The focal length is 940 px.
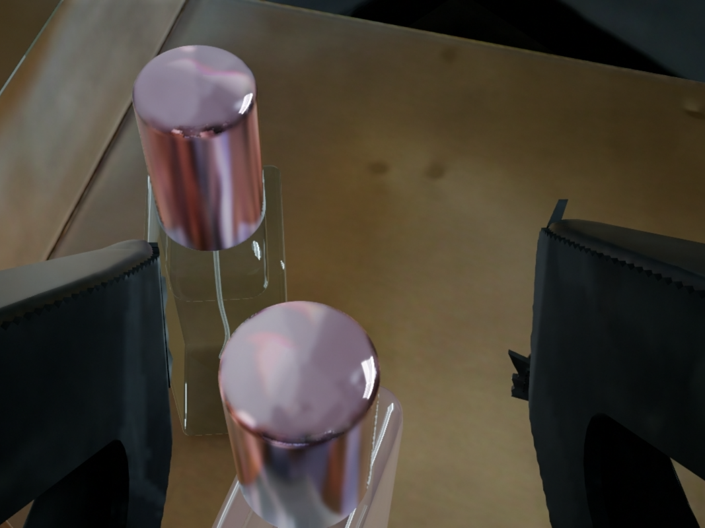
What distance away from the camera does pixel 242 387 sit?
0.106 meters

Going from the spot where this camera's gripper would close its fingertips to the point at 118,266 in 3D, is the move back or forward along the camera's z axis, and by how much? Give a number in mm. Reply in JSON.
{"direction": "back", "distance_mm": 18}

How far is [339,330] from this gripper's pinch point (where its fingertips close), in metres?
0.033

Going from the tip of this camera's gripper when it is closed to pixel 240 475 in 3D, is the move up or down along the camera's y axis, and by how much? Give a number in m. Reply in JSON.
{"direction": "down", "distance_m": 0.025}

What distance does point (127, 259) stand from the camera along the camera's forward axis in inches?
2.46

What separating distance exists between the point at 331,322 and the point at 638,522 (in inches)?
2.13

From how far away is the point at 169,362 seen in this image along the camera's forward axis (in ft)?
0.260

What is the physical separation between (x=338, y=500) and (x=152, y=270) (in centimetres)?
6.4

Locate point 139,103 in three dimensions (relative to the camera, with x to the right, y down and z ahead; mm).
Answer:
(-32, -24, 139)

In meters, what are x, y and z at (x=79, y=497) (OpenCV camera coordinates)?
(-0.018, 0.016, 0.064)

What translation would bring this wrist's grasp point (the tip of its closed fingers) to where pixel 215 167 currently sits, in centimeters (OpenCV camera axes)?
(-2.1, -1.8, 6.6)

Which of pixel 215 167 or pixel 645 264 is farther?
pixel 215 167

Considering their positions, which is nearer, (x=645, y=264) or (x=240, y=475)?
(x=645, y=264)

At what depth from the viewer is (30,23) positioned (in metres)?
0.199

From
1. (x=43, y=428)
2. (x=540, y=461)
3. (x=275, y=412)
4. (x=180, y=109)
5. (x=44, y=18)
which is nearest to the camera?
(x=43, y=428)

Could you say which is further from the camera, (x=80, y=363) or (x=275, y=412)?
(x=275, y=412)

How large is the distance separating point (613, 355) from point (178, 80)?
3.92 inches

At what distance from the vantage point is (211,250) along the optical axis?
0.526ft

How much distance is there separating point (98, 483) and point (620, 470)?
0.036 m

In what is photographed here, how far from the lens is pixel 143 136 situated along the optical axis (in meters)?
0.143

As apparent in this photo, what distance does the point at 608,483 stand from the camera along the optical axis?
64mm

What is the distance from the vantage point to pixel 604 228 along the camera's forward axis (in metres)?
0.067

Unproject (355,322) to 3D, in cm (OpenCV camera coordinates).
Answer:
(0.0, 0.7, 11.2)

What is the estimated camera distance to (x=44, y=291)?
4.6 cm

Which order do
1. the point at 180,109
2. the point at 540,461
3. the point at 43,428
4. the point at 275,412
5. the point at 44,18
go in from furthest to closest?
the point at 44,18 > the point at 180,109 > the point at 275,412 > the point at 540,461 > the point at 43,428

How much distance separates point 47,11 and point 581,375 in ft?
0.581
